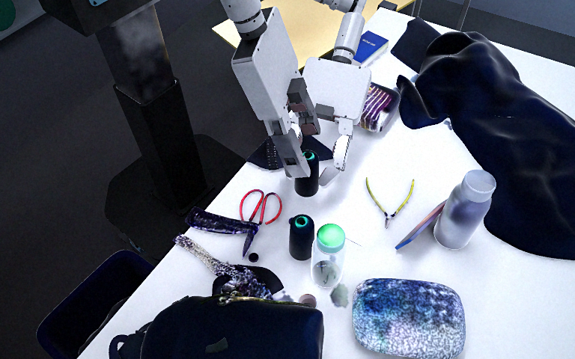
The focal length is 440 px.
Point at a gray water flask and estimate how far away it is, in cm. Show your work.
Location: (448, 231)
Edges: (443, 209), (477, 226)
Size in pixels = sqrt((477 - 443)^2 + (226 - 209)^2) = 38 px
Physical size ≈ 7.3 cm
Depth = focal length * physical size / size in pixels = 440 * 7.3 / 38 = 84.5 cm
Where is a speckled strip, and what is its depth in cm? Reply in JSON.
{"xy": [249, 282], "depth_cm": 91.5}
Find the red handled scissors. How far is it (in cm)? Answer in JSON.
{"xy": [264, 200], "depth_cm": 104.2}
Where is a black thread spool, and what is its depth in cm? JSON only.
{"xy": [301, 250], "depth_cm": 91.6}
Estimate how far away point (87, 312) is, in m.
1.434
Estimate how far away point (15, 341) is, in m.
1.615
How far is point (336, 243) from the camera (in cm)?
79.4
